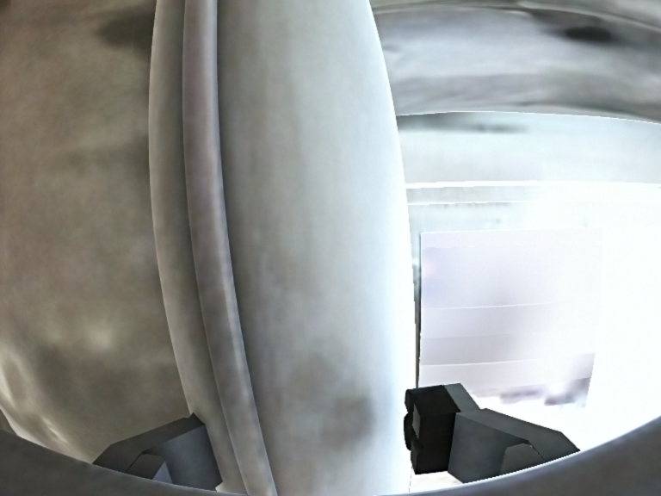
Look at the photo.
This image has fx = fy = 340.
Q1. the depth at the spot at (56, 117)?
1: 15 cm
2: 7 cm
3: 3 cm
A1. 1

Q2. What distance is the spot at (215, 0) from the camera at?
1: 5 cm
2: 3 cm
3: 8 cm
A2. 1

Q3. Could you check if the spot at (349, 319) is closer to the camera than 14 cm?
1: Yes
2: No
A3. 1

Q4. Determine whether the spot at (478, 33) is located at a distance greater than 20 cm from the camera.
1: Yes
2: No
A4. 1

